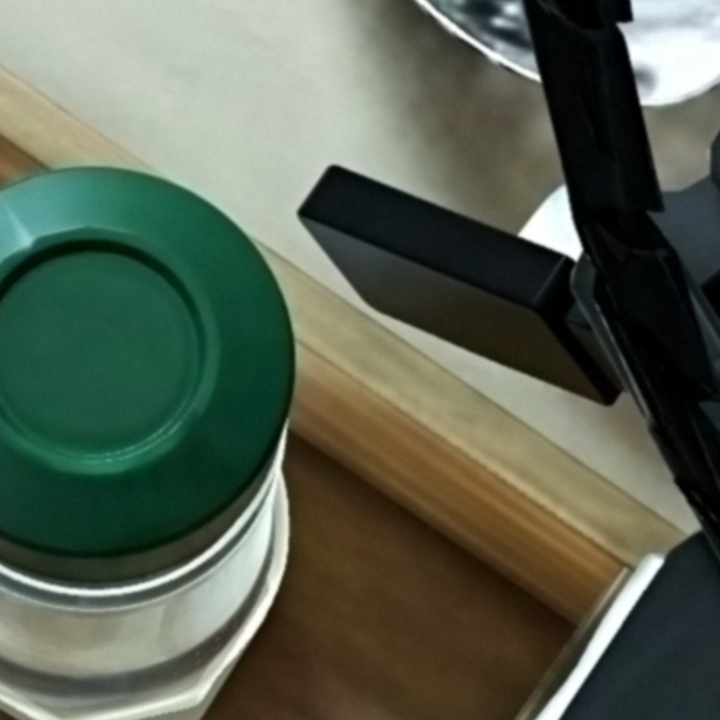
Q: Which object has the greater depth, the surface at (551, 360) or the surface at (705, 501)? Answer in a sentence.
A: The surface at (551, 360) is further.
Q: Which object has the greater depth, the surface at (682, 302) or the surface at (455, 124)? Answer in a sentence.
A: The surface at (455, 124) is further.
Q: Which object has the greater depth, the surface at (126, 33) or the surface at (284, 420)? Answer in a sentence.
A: The surface at (126, 33) is further.
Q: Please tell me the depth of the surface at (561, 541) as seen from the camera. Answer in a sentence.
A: The surface at (561, 541) sits about 513 mm away.
